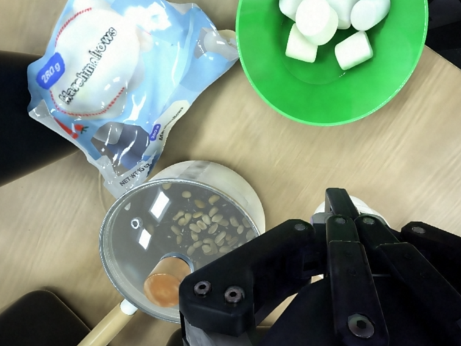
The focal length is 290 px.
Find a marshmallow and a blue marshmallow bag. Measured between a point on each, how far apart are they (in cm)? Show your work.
Marshmallow: at (369, 9), depth ~ 24.7 cm
Blue marshmallow bag: at (106, 66), depth ~ 24.6 cm
Gap across the image ~ 23.3 cm
Depth gap = 24.7 - 24.6 = 0.1 cm
Total distance = sqrt(gap across the image**2 + depth gap**2) = sqrt(23.3**2 + 0.1**2) = 23.3 cm
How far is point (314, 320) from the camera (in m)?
0.077
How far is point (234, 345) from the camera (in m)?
0.076
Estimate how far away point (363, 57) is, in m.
0.273
